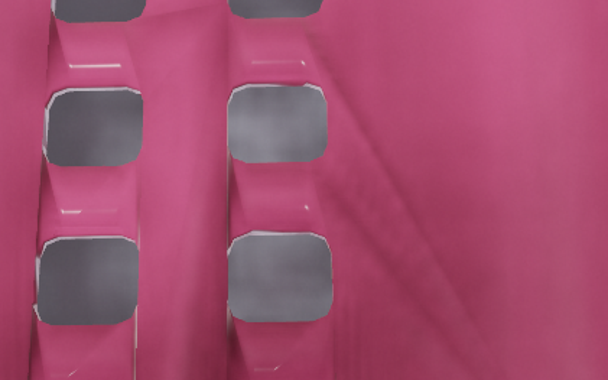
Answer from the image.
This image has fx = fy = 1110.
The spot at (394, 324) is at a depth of 3 inches.
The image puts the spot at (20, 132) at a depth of 3 inches.
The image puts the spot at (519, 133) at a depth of 3 inches.
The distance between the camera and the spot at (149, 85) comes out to 3 inches.
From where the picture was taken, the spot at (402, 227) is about 3 inches away.
